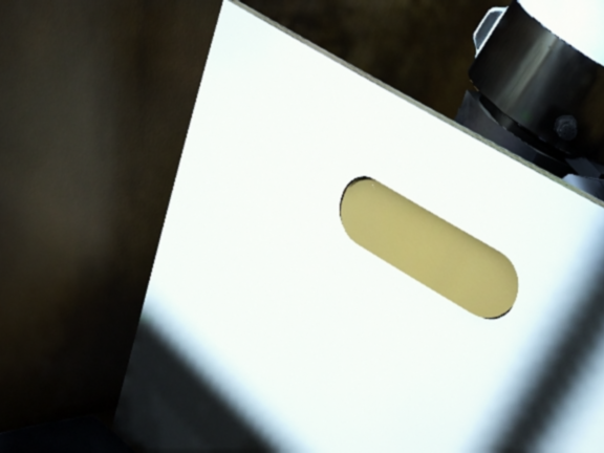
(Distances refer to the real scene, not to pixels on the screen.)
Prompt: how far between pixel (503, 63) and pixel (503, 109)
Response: 2.3cm

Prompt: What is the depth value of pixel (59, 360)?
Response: 94.5cm

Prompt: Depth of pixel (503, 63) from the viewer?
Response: 87.0cm

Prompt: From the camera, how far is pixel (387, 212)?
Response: 81.8cm

